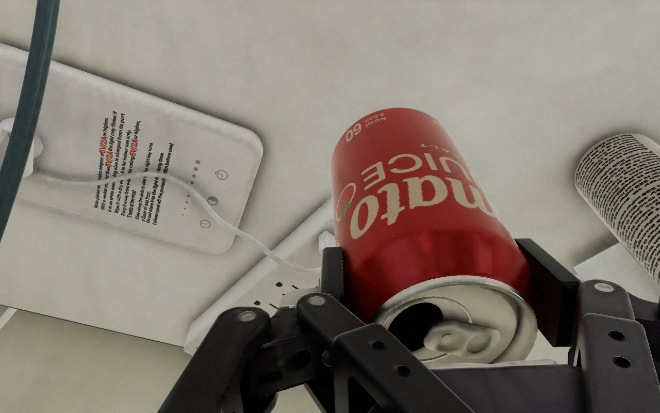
Operator: Is the dark blue power cable higher or lower than the gripper's aim point in the wrist camera, and by what distance?
Robot: Up by 9.2 cm
Operator: Which direction and how far sideways to align the fingertips with the thin cord near <113, 179>?
Robot: Left by 18.4 cm
Operator: How far is the dark blue power cable beyond where the jaws currently end, along the gripper axis?
Robot: 6.8 cm
Operator: Where's the dark blue power cable relative to the claw, left or right?
Robot: Left
Operator: Distance from the jaw tips to the thin cord near <113, 179> along the approach axis?
Robot: 14.0 cm
